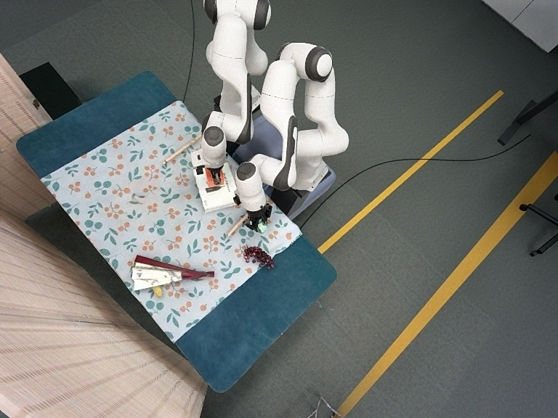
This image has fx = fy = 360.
(1) is the surface at (x=401, y=343) closer than 15ft to the camera
Solution: yes
(2) Check whether the distance from the camera to the surface at (x=404, y=142) is below 20ft.
Solution: yes
(3) If I'm looking through this camera, how far away is the surface at (x=407, y=273) in feet? Leave out the unit.
Solution: 8.1
(4) Which is farther out, the surface at (x=131, y=358) or the surface at (x=418, y=414)?
Solution: surface at (x=418, y=414)
(5) From the camera's point of view, how much farther is the surface at (x=133, y=96) than the surface at (x=319, y=128) in feet? Leave out the unit.
Solution: 1.1
